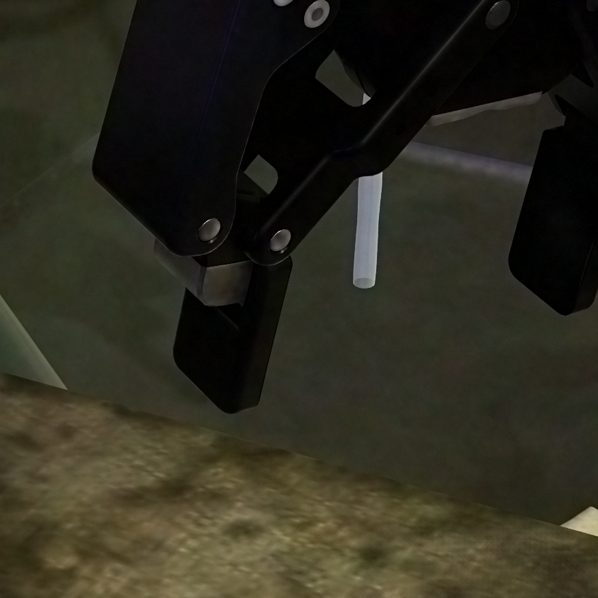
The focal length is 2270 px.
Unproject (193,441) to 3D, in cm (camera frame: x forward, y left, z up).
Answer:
(32.0, 1.5, -2.0)

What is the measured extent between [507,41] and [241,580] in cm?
17.0

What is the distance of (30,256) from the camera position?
695mm

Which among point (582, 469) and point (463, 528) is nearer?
point (463, 528)

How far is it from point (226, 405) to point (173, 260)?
0.035 m

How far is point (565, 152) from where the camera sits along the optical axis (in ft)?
1.601

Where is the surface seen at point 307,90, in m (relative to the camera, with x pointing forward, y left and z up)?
(0.421, -0.002, 0.039)

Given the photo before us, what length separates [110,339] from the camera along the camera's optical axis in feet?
2.139

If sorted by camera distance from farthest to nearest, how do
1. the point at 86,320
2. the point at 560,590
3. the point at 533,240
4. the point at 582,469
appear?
the point at 86,320
the point at 582,469
the point at 533,240
the point at 560,590

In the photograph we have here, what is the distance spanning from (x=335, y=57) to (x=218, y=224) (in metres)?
0.354

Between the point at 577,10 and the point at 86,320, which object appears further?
the point at 86,320

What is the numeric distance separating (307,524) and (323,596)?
16 millimetres

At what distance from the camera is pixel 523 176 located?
2.421 ft

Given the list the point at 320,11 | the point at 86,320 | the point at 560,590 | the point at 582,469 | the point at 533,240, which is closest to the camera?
the point at 560,590

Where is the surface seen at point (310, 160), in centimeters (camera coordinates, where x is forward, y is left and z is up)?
(41.4, -0.2, 2.5)

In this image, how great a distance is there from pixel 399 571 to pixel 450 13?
148 mm

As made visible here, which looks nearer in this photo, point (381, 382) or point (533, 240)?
point (533, 240)

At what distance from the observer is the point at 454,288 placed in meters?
0.682

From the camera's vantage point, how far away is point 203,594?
0.946 feet

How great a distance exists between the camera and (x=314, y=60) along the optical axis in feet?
1.429

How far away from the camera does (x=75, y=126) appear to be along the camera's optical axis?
0.743 m

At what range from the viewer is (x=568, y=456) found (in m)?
0.603
